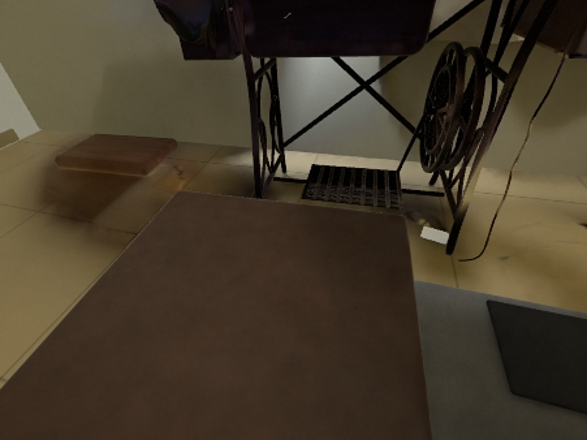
camera range to point (221,233): 13.6 inches
range to point (267,388): 8.7 inches
depth at point (469,404): 16.6 inches
deeper of point (368,330) and point (246,16): point (246,16)
point (450,358) z-depth: 18.3 inches
estimated depth of point (26,367): 9.1 inches
